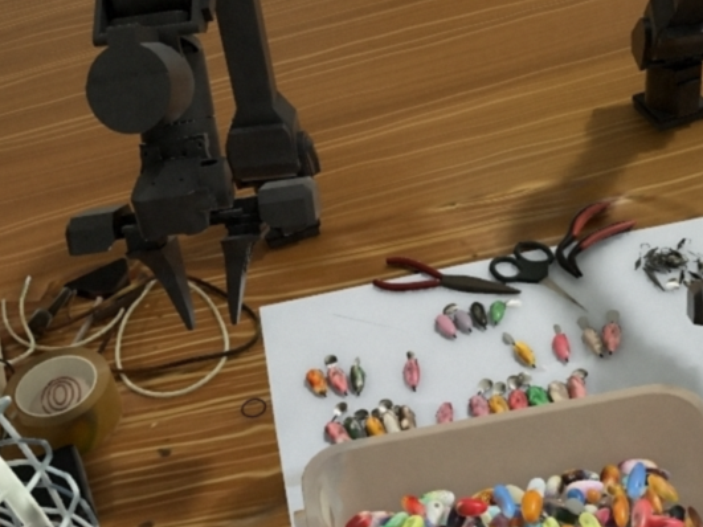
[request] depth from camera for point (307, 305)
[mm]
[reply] 1094 mm
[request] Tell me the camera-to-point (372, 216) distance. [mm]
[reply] 1201 mm
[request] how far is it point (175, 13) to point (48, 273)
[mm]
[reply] 568 mm
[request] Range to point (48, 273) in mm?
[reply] 1205 mm
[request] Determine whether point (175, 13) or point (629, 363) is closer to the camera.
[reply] point (175, 13)
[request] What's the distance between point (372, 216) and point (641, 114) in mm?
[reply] 340 mm
